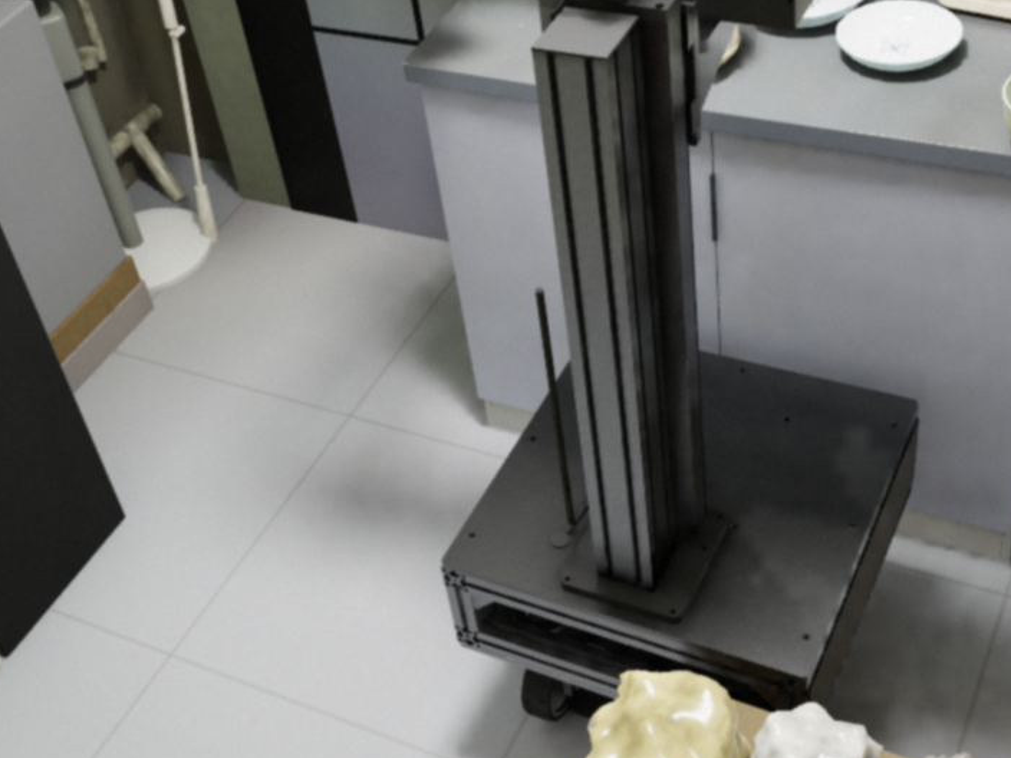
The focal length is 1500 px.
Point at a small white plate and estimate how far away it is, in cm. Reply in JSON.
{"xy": [899, 25], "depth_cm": 214.5}
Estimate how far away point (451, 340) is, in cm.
301.1
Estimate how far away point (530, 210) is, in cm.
237.5
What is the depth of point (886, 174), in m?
2.017
